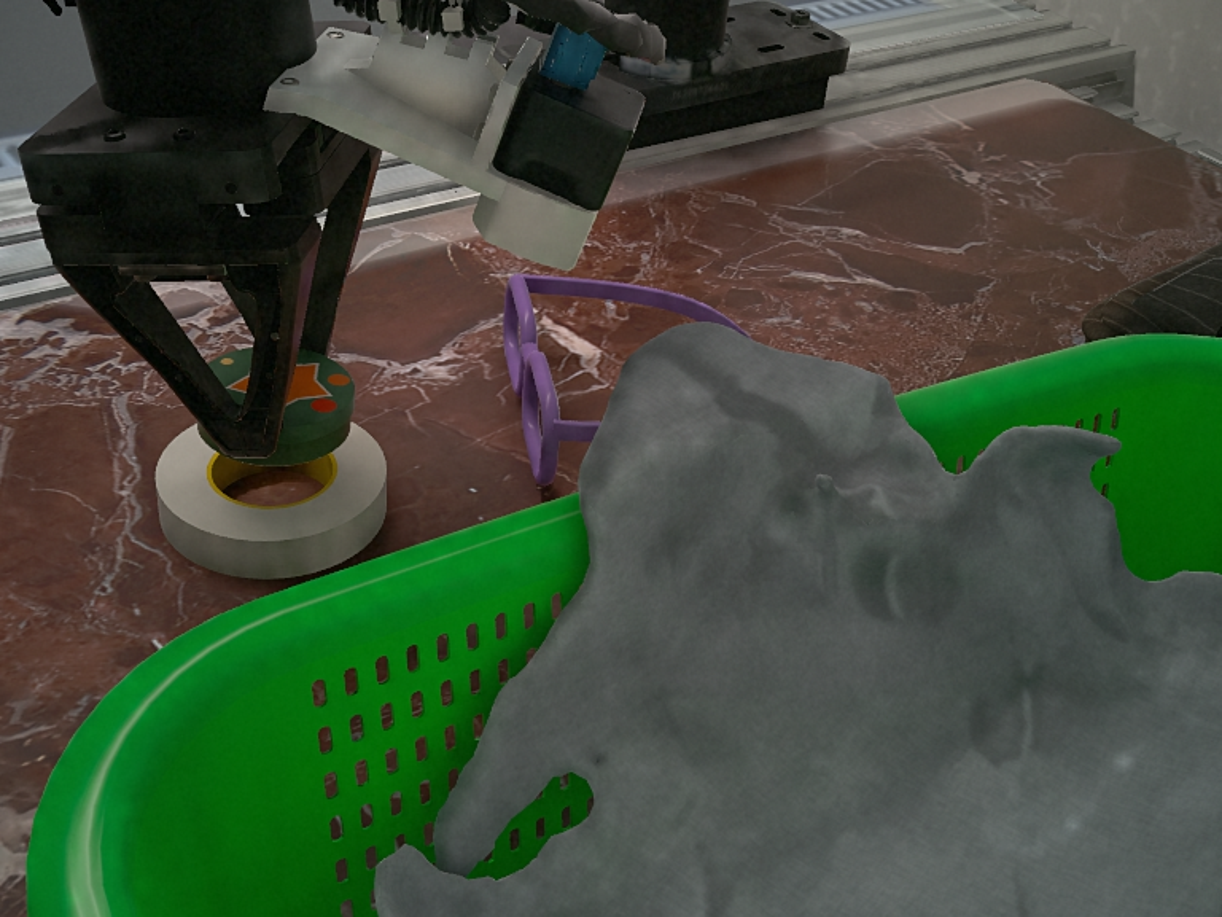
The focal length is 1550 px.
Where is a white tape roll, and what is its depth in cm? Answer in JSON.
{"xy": [303, 527], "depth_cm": 47.1}
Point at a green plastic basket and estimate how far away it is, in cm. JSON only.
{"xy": [166, 777], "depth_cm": 29.2}
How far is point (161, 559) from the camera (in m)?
0.476
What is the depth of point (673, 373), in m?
0.368
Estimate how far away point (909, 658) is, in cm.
38.0
